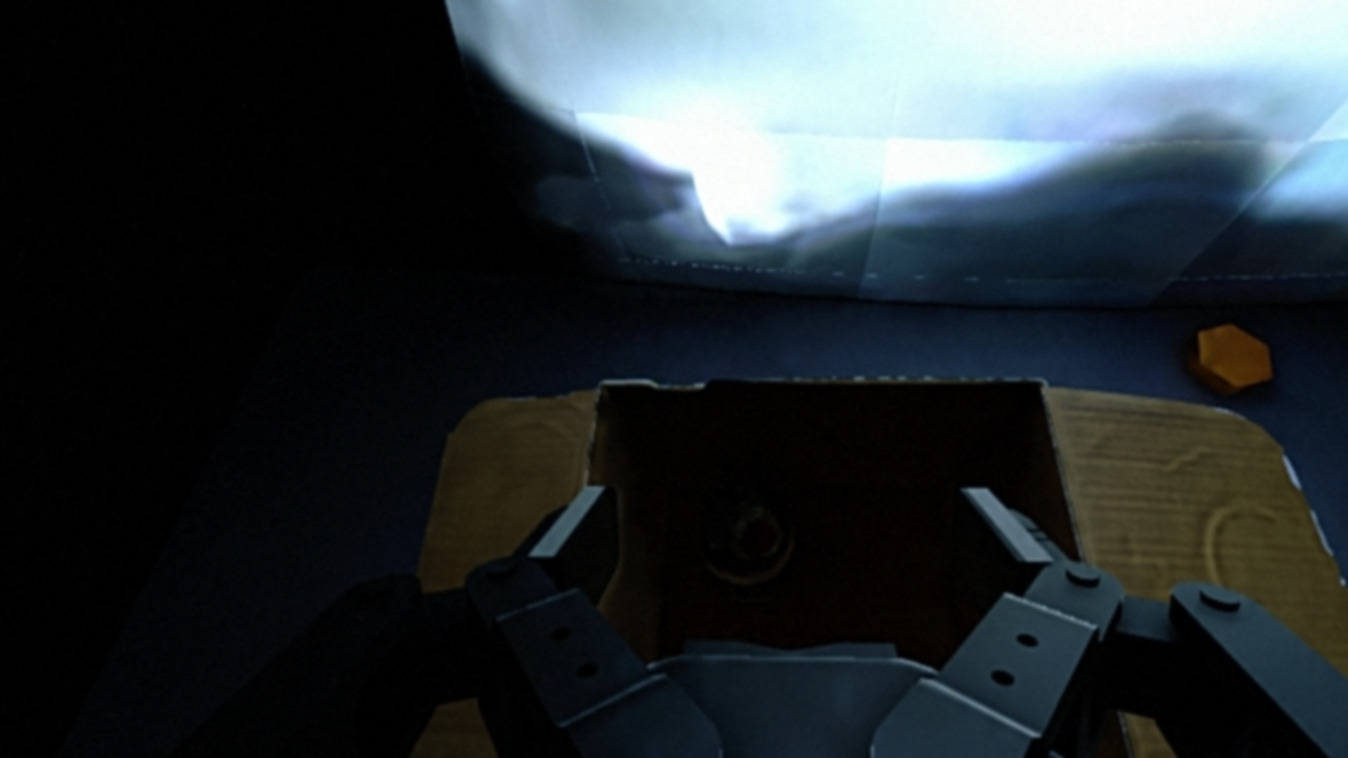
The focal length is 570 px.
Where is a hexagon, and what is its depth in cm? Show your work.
Location: (1207, 360)
Opposite edges: (1220, 326), (1236, 392)
Apparent size = √((1236 − 1220)² + (392 − 326)²) = 68 px
Real size ≈ 5.0 cm
Depth = focal length × real size ÷ apparent size = 570 × 5.0 ÷ 68 = 41.9 cm
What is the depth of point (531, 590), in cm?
9.5
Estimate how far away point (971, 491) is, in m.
0.14
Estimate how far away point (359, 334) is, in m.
0.45
